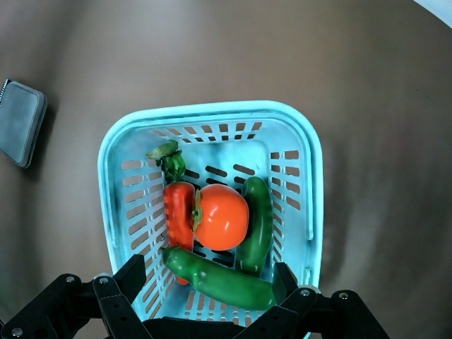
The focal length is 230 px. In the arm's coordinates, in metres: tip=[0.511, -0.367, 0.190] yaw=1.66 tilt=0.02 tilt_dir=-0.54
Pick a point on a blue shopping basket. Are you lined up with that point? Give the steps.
Blue shopping basket: pixel (129, 138)
Where the gripper would land: (216, 228)
Error right in the picture: about -0.082 m
Error up in the picture: about 0.093 m
Picture right, in the arm's axes = (cos(yaw), sin(yaw)) = (cos(1.66), sin(1.66)) = (-0.089, 0.996)
Picture up, in the arm's axes = (-sin(yaw), cos(yaw)) = (-0.996, -0.089)
Move = error right * picture right + error up * picture up = -0.082 * (-0.089, 0.996) + 0.093 * (-0.996, -0.089) = (-0.085, -0.090) m
Goal = tip + move = (0.511, -0.367) + (-0.085, -0.090) = (0.426, -0.457) m
Distance to move = sqrt((-0.085)^2 + (-0.090)^2) = 0.124 m
Lined up (within 0.02 m)? 0.124 >= 0.02, so no
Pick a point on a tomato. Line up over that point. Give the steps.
Tomato: pixel (226, 227)
Where the gripper would land: (216, 228)
Error right in the picture: about 0.010 m
Error up in the picture: about 0.001 m
Picture right, in the arm's axes = (cos(yaw), sin(yaw)) = (cos(1.66), sin(1.66)) = (-0.089, 0.996)
Picture up, in the arm's axes = (-sin(yaw), cos(yaw)) = (-0.996, -0.089)
Move = error right * picture right + error up * picture up = 0.010 * (-0.089, 0.996) + 0.001 * (-0.996, -0.089) = (-0.002, 0.010) m
Goal = tip + move = (0.511, -0.367) + (-0.002, 0.010) = (0.509, -0.357) m
Distance to move = sqrt((-0.002)^2 + 0.010^2) = 0.010 m
Lined up already (within 0.02 m)? 0.010 < 0.02, so yes
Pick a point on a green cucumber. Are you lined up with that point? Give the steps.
Green cucumber: pixel (191, 270)
Where the gripper would land: (216, 228)
Error right in the picture: about -0.032 m
Error up in the picture: about -0.068 m
Picture right, in the arm's axes = (cos(yaw), sin(yaw)) = (cos(1.66), sin(1.66)) = (-0.089, 0.996)
Picture up, in the arm's axes = (-sin(yaw), cos(yaw)) = (-0.996, -0.089)
Move = error right * picture right + error up * picture up = -0.032 * (-0.089, 0.996) + (-0.068) * (-0.996, -0.089) = (0.071, -0.026) m
Goal = tip + move = (0.511, -0.367) + (0.071, -0.026) = (0.582, -0.393) m
Distance to move = sqrt(0.071^2 + (-0.026)^2) = 0.076 m
Lined up (within 0.02 m)? 0.076 >= 0.02, so no
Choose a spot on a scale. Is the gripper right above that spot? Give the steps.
Scale: pixel (20, 135)
Where the gripper would land: (216, 228)
Error right in the picture: about -0.380 m
Error up in the picture: about 0.110 m
Picture right, in the arm's axes = (cos(yaw), sin(yaw)) = (cos(1.66), sin(1.66)) = (-0.089, 0.996)
Picture up, in the arm's axes = (-sin(yaw), cos(yaw)) = (-0.996, -0.089)
Move = error right * picture right + error up * picture up = -0.380 * (-0.089, 0.996) + 0.110 * (-0.996, -0.089) = (-0.076, -0.388) m
Goal = tip + move = (0.511, -0.367) + (-0.076, -0.388) = (0.435, -0.755) m
Distance to move = sqrt((-0.076)^2 + (-0.388)^2) = 0.395 m
Lined up (within 0.02 m)? 0.395 >= 0.02, so no
